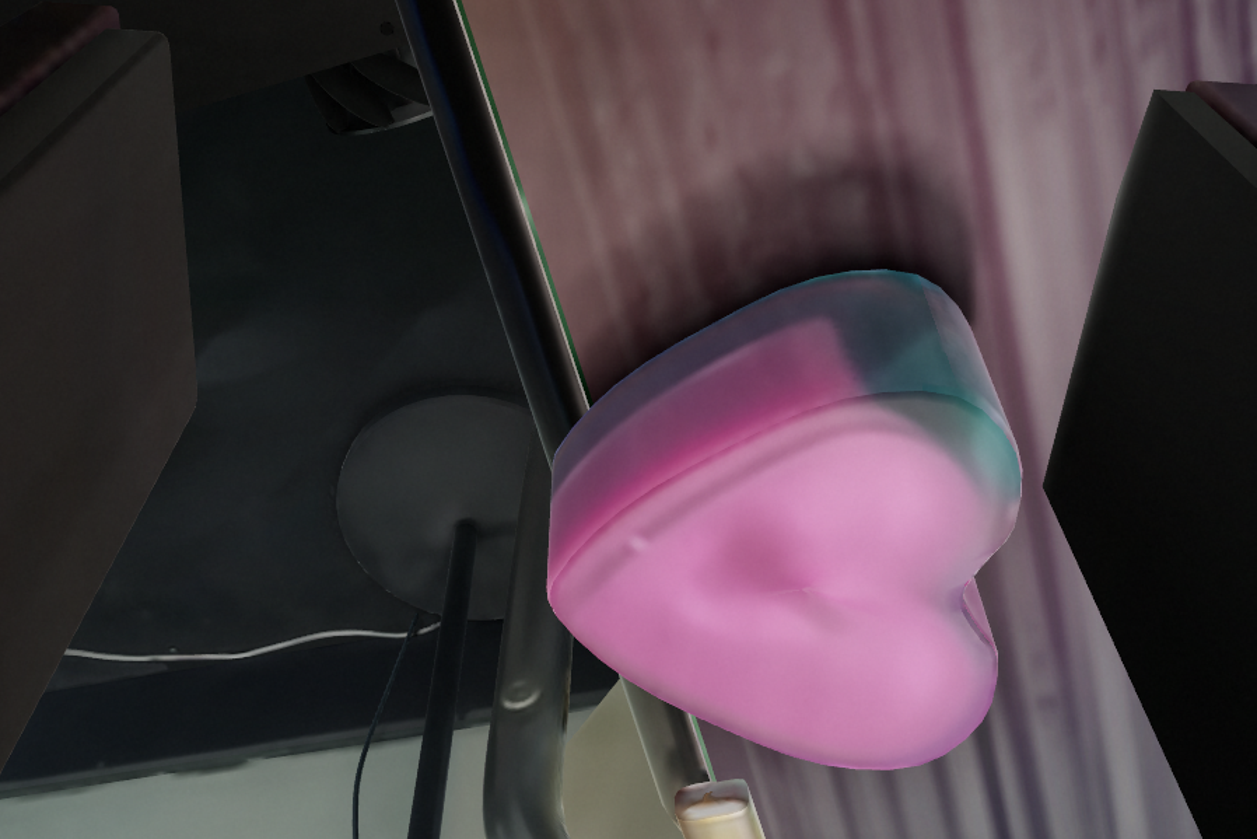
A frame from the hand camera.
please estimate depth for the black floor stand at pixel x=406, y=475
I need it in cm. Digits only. 145.5
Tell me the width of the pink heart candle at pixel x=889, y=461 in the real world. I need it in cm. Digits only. 4.5
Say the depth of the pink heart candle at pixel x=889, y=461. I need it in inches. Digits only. 4.9
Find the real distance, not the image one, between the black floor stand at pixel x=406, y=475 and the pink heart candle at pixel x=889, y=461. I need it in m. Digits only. 1.345
